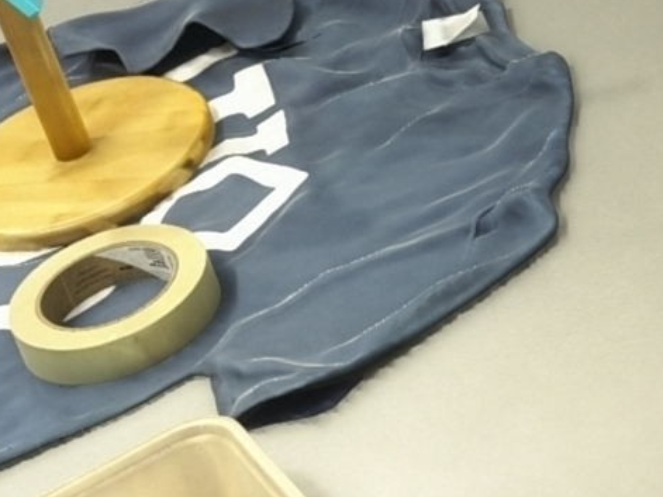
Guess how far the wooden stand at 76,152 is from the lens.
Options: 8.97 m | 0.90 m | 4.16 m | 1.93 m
1.93 m
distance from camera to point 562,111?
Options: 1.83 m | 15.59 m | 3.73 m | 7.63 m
1.83 m
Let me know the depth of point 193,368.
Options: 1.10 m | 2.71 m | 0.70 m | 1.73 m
1.73 m
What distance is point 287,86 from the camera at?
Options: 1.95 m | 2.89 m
1.95 m
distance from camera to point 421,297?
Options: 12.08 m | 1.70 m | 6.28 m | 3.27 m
1.70 m
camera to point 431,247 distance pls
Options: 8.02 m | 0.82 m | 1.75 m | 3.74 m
1.75 m
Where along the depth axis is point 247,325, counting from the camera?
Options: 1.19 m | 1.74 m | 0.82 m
1.74 m
